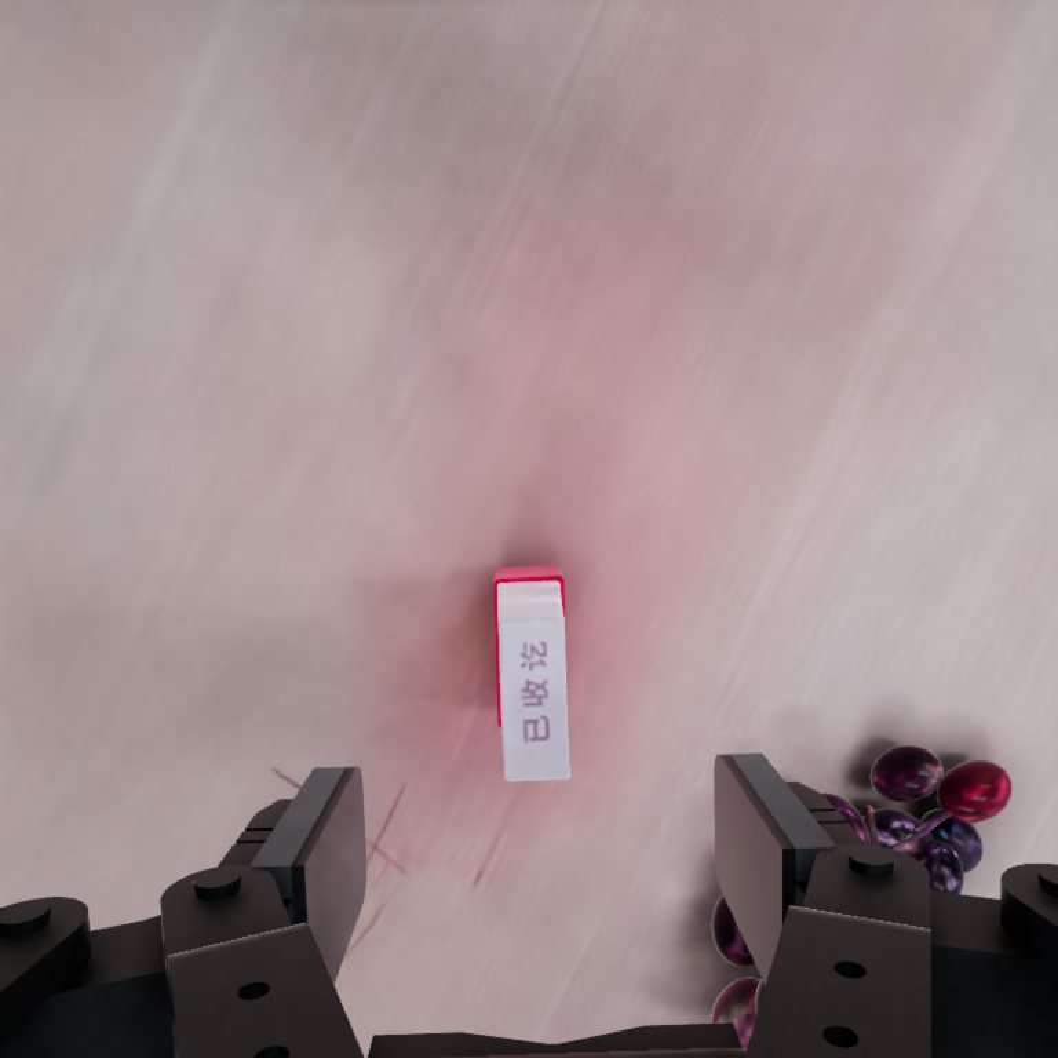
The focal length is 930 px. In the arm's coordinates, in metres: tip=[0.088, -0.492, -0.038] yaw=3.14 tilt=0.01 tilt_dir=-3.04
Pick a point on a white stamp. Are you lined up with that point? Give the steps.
White stamp: pixel (540, 722)
Going straight down, the gripper lands at: (533, 739)
Offset right in the image ≈ 0.002 m
Offset up in the image ≈ 0.003 m
Image right, in the arm's axes = (cos(yaw), sin(yaw)) = (cos(3.14), sin(3.14)) = (-1.000, 0.002)
Image up, in the arm's axes = (-sin(yaw), cos(yaw)) = (-0.002, -1.000)
Move = offset right * image right + offset up * image up = 0.002 * (-1.000, 0.002) + 0.003 * (-0.002, -1.000) = (-0.002, -0.003) m
Goal = tip + move = (0.088, -0.492) + (-0.002, -0.003) = (0.086, -0.495) m
Length of the move = sqrt((-0.002)^2 + (-0.003)^2) = 0.004 m
Lined up (within 0.02 m)? 0.004 < 0.02, so yes
